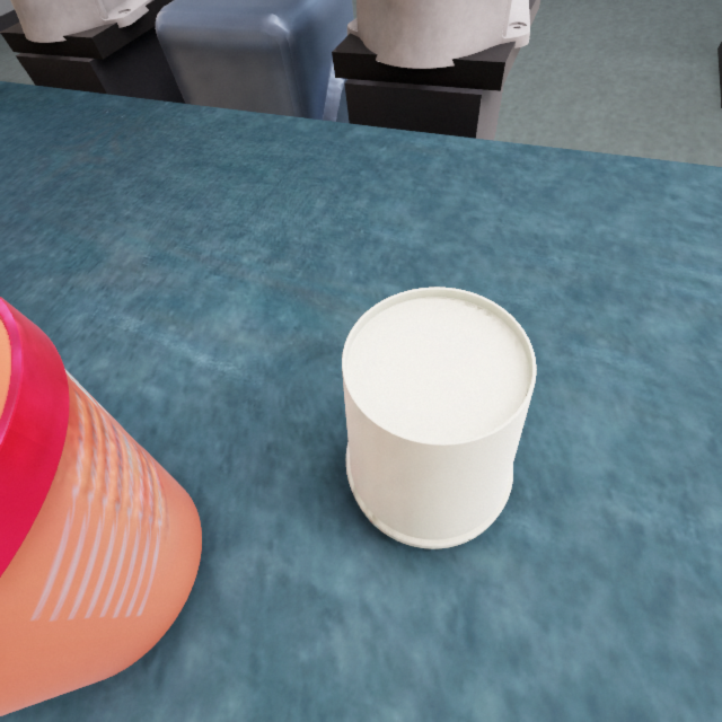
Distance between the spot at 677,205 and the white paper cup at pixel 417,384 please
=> about 268 millimetres
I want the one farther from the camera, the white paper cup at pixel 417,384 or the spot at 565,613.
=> the spot at 565,613
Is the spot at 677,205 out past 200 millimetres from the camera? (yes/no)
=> yes
